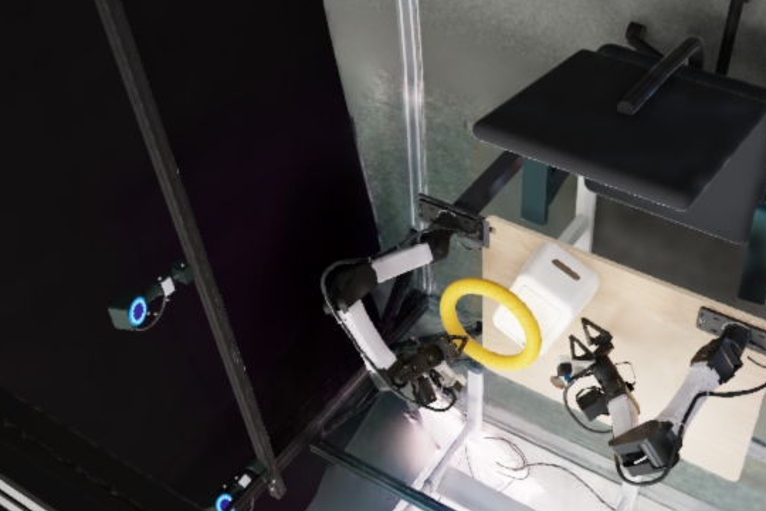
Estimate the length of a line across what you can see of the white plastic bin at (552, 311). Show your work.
Real size ≈ 17.1 cm
Edge pixels: (517, 275), (572, 319)
Size in the image = √((572 − 517)² + (319 − 275)²) = 70 px
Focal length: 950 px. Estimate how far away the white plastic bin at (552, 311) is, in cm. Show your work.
Distance = focal length × real size / size in the image = 950 × 17.1 / 70 = 232.1 cm
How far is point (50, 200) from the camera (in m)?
2.546
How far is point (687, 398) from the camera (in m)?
2.074
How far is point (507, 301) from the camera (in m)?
2.285
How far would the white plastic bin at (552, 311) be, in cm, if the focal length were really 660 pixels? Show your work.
Distance = focal length × real size / size in the image = 660 × 17.1 / 70 = 161.2 cm
